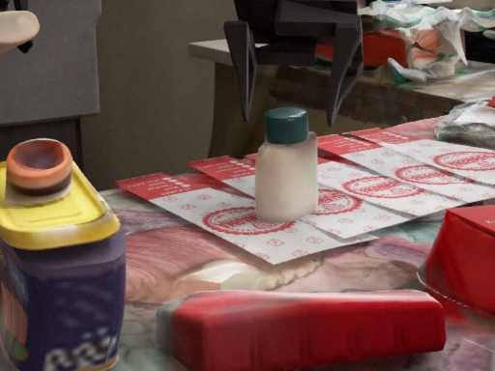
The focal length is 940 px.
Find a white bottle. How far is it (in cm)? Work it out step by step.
Location: (285, 187)
Edges: (286, 144), (286, 221)
Size in pixels = 221 - 144 = 77 px
Real size ≈ 6.4 cm
Depth = focal length · real size / size in pixels = 940 · 6.4 / 77 = 78.1 cm
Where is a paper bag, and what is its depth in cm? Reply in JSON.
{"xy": [336, 206], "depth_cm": 81.4}
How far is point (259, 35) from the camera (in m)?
0.831
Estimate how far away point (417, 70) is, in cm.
138.2
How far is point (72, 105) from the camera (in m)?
1.184
